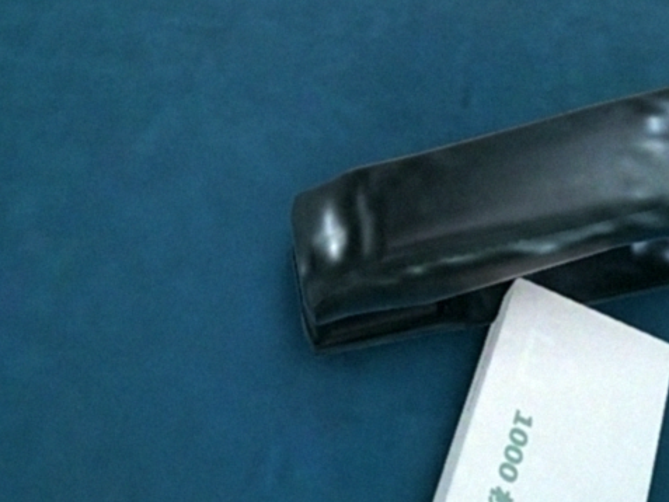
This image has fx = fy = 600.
measured depth of the small white box near [514, 464]:
4.7 inches
viewer distance to the black stapler near [490, 215]:
4.2 inches
3D dist the black stapler near [490, 215] to the small white box near [514, 464]:
2.0 inches
farther from camera (pixel [533, 293] vs pixel [348, 274]):
pixel [533, 293]
3D distance between pixel [647, 133] and pixel [602, 138]:
0.3 inches
lens-to-pixel [650, 383] distance:
5.0 inches
